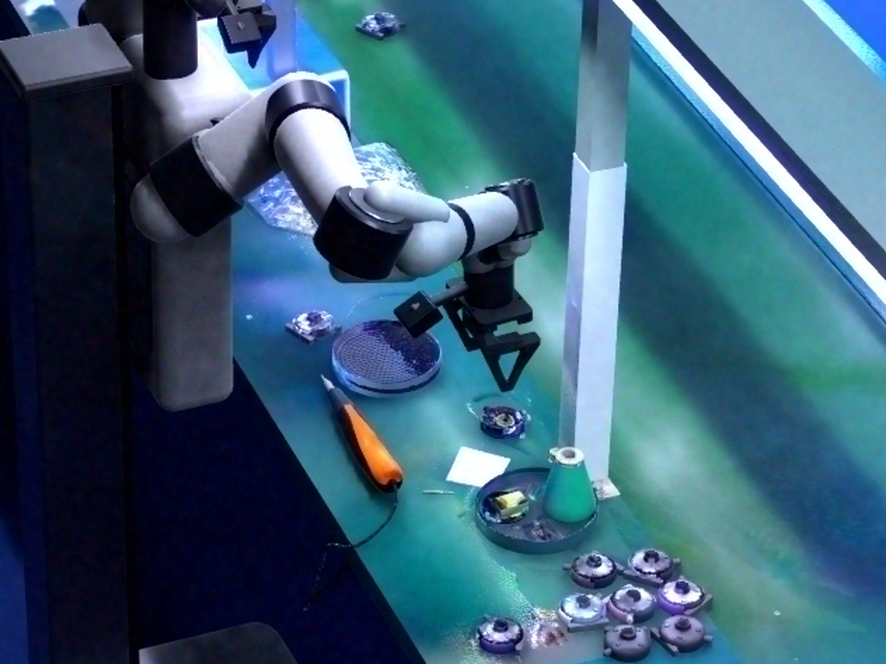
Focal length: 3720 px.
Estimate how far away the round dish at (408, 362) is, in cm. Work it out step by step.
True span ~ 12.9 cm
Opposite edges: (332, 358), (441, 358)
Span in the image = 441 - 332 = 109 px
Depth = focal length * true span / span in the image = 3720 * 12.9 / 109 = 440.3 cm
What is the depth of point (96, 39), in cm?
408.1
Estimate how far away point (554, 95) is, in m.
4.965
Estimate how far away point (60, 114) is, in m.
4.033
